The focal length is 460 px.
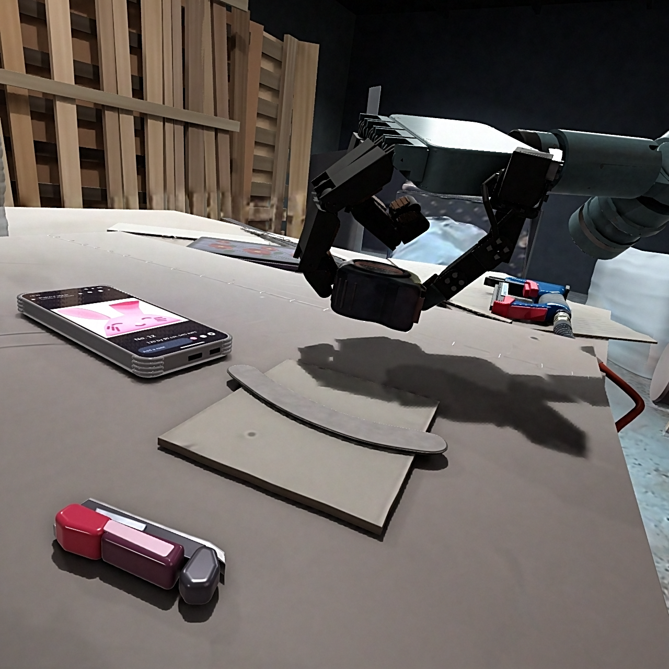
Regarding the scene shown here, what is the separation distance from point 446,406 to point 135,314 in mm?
235

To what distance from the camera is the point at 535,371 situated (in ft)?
1.295

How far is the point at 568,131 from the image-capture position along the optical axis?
1.168ft

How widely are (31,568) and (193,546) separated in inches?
1.99

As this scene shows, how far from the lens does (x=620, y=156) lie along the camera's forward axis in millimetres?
358

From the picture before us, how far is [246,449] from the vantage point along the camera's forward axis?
0.712 feet

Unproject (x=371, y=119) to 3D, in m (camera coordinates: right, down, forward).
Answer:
(0.029, -0.165, 0.353)

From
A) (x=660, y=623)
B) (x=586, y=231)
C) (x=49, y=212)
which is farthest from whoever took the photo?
(x=49, y=212)

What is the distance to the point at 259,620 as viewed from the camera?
0.142m

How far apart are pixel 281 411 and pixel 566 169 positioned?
28.4cm

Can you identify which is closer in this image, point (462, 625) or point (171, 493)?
point (462, 625)

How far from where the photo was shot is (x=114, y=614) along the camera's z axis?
0.450ft

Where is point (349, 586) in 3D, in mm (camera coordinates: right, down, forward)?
(5, 86, 159)

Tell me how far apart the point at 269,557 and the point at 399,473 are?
7.5 cm

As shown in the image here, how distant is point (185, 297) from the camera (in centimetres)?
45.7

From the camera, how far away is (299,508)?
0.192 meters

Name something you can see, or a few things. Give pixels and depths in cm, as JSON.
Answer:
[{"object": "smartphone", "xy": [99, 310], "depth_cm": 34.4}, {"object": "curved flat strip", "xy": [261, 388], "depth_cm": 27.2}, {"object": "small red stapler", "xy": [169, 552], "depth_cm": 14.5}, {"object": "black measuring tape", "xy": [396, 309], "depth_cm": 32.3}, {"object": "beige rectangular board", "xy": [254, 453], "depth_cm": 21.5}, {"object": "dark red hose", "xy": [625, 387], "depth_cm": 50.3}]

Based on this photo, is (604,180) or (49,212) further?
(49,212)
